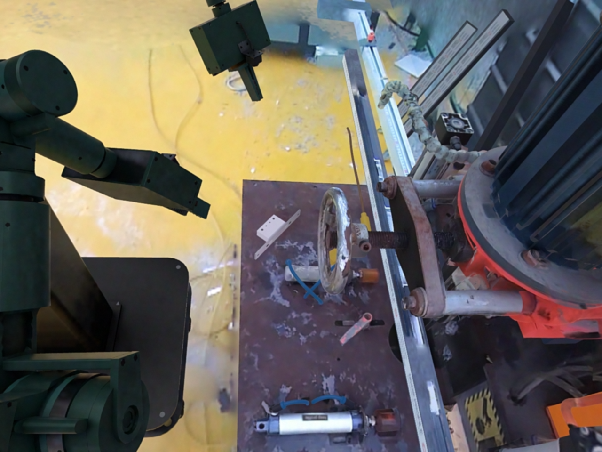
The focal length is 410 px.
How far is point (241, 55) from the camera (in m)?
0.816
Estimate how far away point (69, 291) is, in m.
0.798
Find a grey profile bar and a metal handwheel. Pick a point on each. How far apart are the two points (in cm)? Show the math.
Grey profile bar: at (440, 59), depth ≈ 192.1 cm
Metal handwheel: at (354, 239), depth ≈ 41.6 cm
Gap across the image ≈ 100.3 cm
Depth gap = 192.1 − 41.6 = 150.5 cm
Total distance = √(gap across the image² + depth gap²) = √(100.3² + 150.5²) = 180.9 cm
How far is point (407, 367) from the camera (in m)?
0.717
